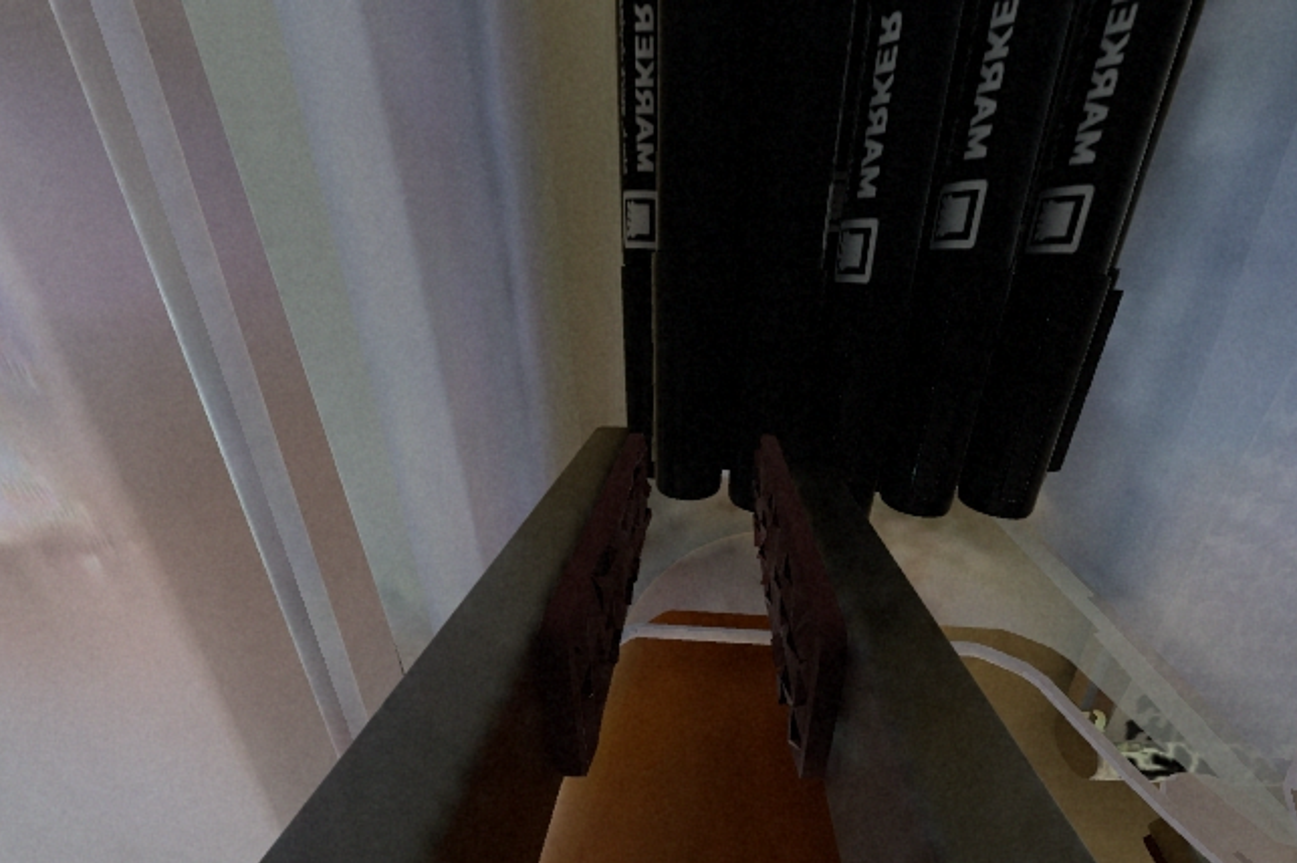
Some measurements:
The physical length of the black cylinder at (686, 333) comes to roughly 1.8 inches.
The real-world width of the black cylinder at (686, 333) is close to 0.5 inches.
